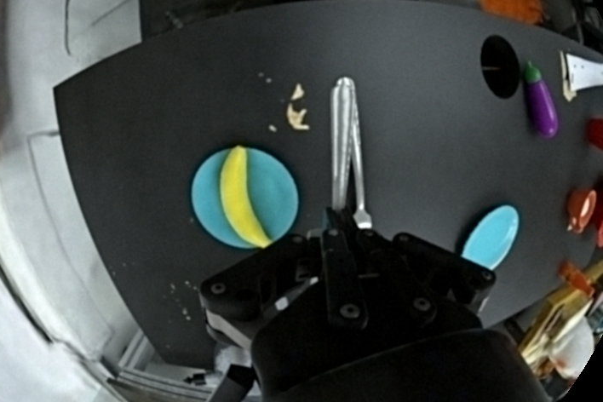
1. Need to know: does aligning with the purple toy eggplant require a leftward move of the jaws?
nope
2. what's the in-plane offset to the yellow toy banana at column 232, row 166 from the tool tip's line
I need it in cm.
7.9 centimetres to the left; 2.6 centimetres up
3. In the wrist camera image, what side-to-side and up-down translation aligns the tool tip with the blue plate at column 491, row 249? I need it in cm.
23.6 centimetres to the right; 8.1 centimetres down
4. My camera shows the purple toy eggplant; should I move up or down in this frame to point straight at it?
up
